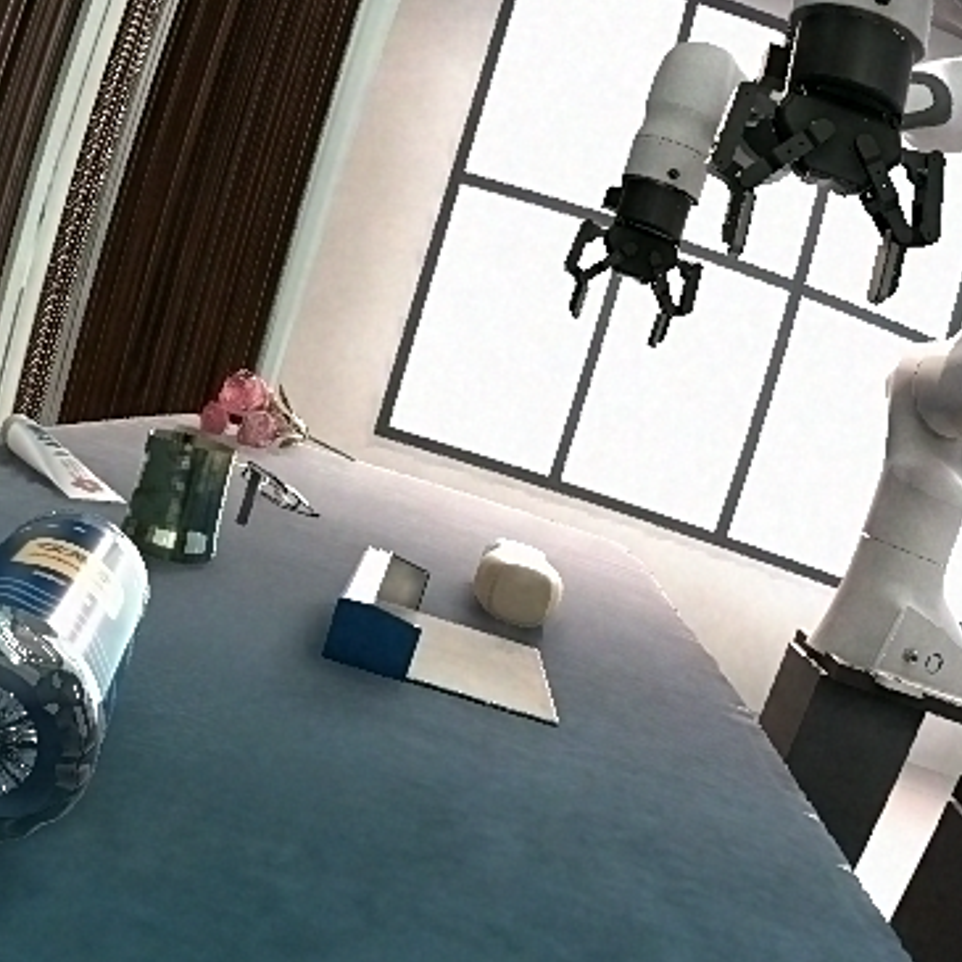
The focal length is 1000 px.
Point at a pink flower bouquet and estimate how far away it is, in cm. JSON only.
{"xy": [246, 388], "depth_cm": 132.3}
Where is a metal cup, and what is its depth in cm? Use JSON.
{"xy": [191, 517], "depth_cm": 64.1}
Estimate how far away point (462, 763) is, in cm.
45.5
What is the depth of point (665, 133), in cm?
91.3
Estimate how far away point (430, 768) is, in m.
0.44
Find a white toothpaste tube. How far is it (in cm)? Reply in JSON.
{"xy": [51, 459], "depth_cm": 79.4}
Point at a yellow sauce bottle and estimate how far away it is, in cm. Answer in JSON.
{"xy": [517, 586], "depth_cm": 75.0}
